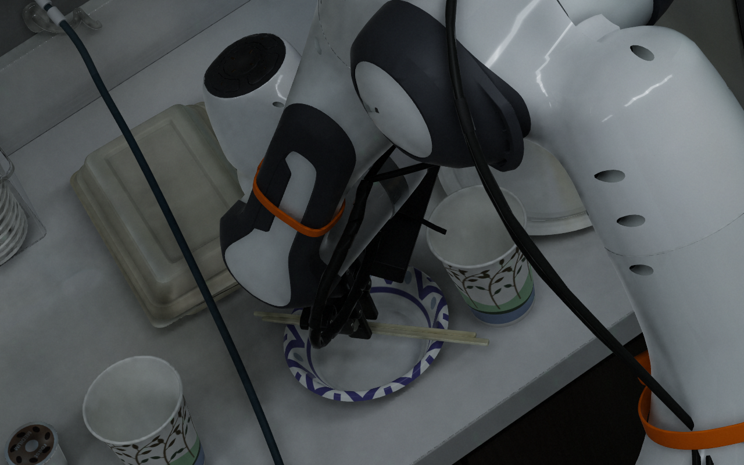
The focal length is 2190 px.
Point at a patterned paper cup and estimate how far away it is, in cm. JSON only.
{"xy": [127, 420], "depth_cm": 193.5}
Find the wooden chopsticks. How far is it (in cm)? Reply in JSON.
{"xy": [413, 335], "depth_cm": 192.0}
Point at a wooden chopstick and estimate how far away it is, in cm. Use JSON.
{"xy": [462, 333], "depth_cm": 190.8}
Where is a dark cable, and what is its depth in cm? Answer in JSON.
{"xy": [153, 185], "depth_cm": 198.1}
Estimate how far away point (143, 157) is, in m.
1.994
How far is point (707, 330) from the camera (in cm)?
126.9
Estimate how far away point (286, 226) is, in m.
1.566
